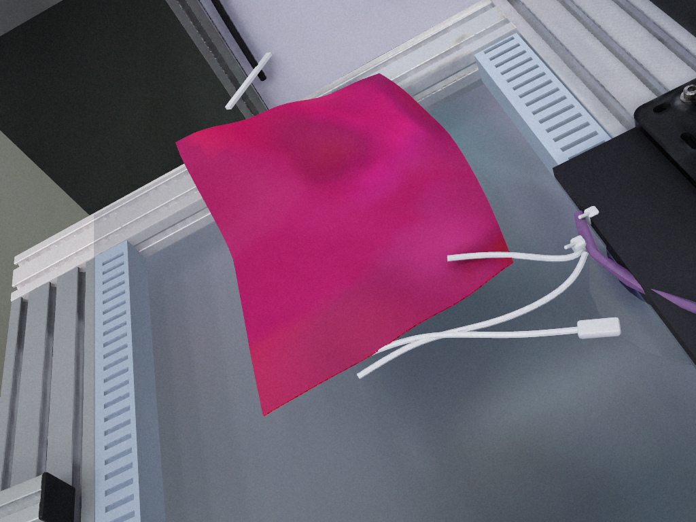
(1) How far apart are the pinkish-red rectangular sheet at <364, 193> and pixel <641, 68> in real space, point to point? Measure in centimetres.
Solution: 21.7 centimeters.
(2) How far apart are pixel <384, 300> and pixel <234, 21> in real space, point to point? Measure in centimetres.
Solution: 27.4 centimeters.
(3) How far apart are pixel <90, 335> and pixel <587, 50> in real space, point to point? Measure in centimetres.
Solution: 44.1 centimeters.
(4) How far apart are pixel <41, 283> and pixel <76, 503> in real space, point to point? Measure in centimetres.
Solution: 22.6 centimeters.
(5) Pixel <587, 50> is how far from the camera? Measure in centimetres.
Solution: 51.3 centimeters.
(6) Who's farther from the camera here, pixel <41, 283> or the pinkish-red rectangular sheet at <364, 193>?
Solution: Pixel <41, 283>.
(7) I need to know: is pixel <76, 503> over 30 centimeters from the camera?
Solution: Yep.
